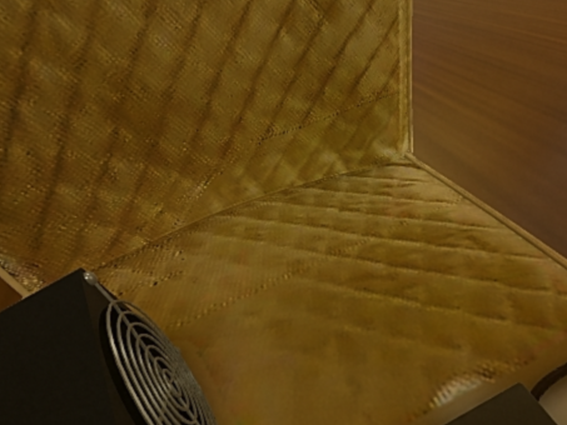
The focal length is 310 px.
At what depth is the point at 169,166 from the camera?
29.8 centimetres

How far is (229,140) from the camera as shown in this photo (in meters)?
0.304

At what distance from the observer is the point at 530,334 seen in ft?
0.631

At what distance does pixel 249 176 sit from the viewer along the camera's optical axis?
33.2 centimetres

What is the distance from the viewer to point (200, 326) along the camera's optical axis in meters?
0.257

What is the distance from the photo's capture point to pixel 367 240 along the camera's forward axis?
0.283m

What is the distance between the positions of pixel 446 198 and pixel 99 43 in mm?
322

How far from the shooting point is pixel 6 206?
10.39 inches

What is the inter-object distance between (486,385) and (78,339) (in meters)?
0.224

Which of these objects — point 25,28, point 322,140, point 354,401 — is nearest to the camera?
point 354,401

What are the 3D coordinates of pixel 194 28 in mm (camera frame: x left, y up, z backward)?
(65, 143, -247)

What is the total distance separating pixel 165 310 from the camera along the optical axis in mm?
275

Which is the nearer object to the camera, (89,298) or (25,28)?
(89,298)

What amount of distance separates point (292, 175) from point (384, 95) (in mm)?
130

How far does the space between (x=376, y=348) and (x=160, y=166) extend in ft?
0.784

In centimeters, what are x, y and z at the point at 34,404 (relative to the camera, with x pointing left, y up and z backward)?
(8.8, -6.9, -12.1)

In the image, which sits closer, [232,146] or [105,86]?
[105,86]

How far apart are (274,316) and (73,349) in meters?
0.142

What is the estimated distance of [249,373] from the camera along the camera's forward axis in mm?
221

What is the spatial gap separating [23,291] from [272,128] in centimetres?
27.0

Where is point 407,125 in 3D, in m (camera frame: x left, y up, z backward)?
(-0.149, 0.102, -0.345)

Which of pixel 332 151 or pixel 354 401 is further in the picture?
pixel 332 151

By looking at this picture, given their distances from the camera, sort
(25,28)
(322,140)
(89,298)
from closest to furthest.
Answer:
1. (89,298)
2. (25,28)
3. (322,140)
